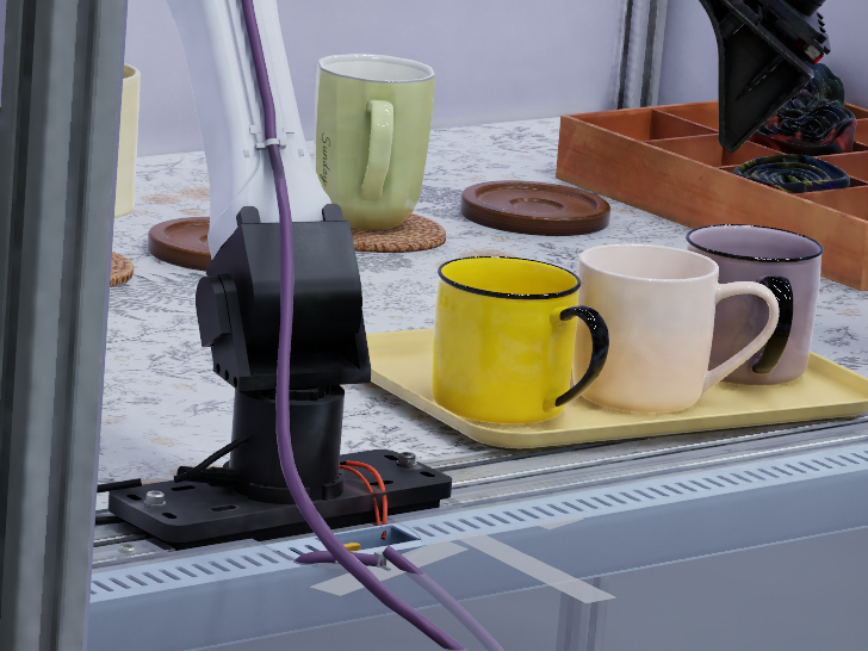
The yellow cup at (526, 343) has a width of 0.11 meters.
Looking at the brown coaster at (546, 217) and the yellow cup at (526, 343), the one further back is the brown coaster.
